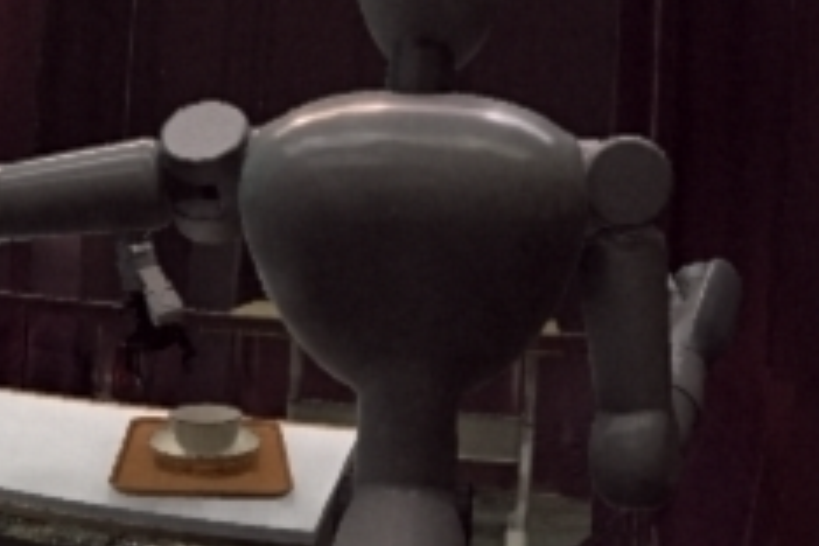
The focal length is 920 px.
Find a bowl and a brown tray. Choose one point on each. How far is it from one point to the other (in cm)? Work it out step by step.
Bowl: at (204, 439), depth ≈ 131.8 cm
Brown tray: at (260, 474), depth ≈ 131.6 cm
Gap in the image plane ≈ 9.9 cm
Depth gap = 131.8 − 131.6 = 0.2 cm
Total distance = √(gap in the image plane² + depth gap²) = √(9.9² + 0.2²) = 9.9 cm
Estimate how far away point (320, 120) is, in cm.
91.4
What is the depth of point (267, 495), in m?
1.209
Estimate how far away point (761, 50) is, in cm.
238.7
